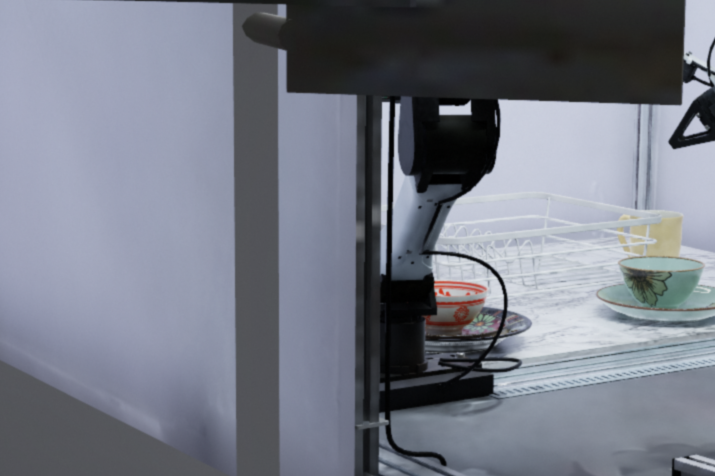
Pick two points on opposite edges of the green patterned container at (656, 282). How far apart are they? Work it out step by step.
Actual span ≈ 10.4 cm
Edges: (624, 282), (699, 282)
Apparent span = 699 - 624 = 75 px
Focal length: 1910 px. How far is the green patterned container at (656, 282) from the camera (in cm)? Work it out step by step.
Distance from the camera = focal length × actual span / apparent span = 1910 × 10.4 / 75 = 264.9 cm
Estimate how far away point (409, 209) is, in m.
2.067
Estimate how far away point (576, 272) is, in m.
2.998
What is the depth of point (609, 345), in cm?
247.5
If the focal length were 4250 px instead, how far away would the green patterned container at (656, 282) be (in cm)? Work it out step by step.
Distance from the camera = focal length × actual span / apparent span = 4250 × 10.4 / 75 = 589.3 cm
